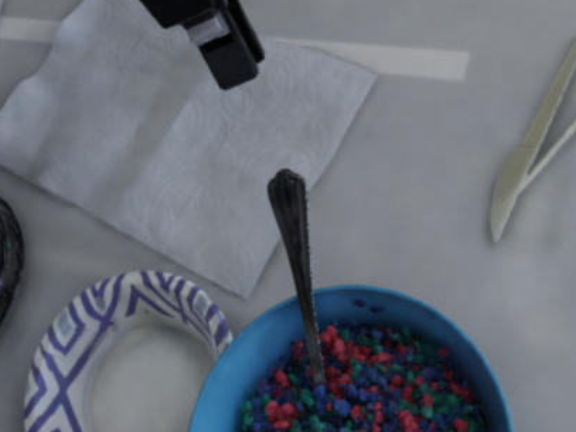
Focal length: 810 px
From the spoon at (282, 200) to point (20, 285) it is 10 in.
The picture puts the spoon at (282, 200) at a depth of 17 in.
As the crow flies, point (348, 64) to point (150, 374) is 10 in.
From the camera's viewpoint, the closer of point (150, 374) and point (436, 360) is point (436, 360).
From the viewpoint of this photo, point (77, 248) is 24 in away.
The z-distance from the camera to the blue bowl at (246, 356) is 18 in.
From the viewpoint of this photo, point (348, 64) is 22 in away.
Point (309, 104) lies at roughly 22 in from the camera.
